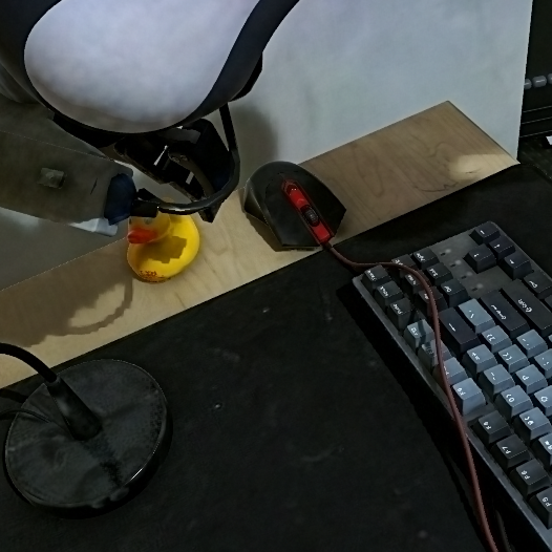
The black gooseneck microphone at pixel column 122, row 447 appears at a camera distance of fifty-one centimetres.
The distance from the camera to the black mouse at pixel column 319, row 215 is sixty-three centimetres.
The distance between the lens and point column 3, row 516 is fifty-one centimetres.
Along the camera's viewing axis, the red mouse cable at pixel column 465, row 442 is forty-seven centimetres out.
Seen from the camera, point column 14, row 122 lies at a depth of thirty-nine centimetres.
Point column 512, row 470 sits forty-four centimetres from the camera.
